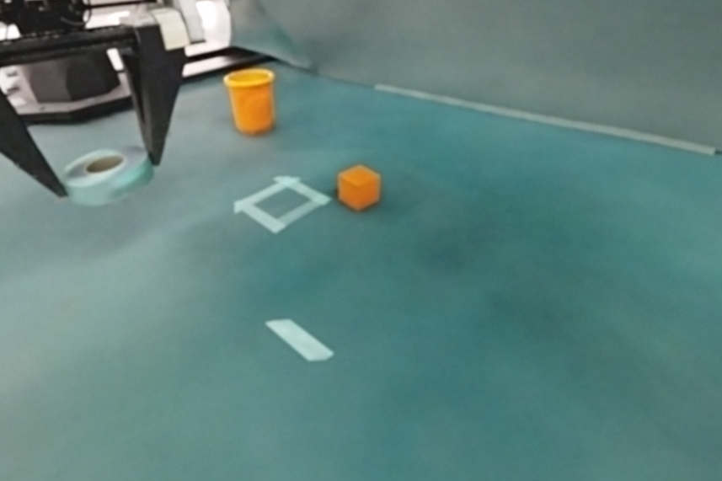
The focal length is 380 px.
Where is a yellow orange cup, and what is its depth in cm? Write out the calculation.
Pixel: (259, 109)
Endpoints: (249, 70), (249, 133)
Size in the image = 133 - 70 = 63 px
Actual size ≈ 8.0 cm
Distance from the camera = focal length · actual size / size in the image = 380 · 8.0 / 63 = 48.3 cm
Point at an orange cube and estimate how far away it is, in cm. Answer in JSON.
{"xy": [356, 188], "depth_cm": 31.1}
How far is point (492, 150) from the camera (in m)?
0.41
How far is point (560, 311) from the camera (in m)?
0.22
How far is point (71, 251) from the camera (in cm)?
29.7
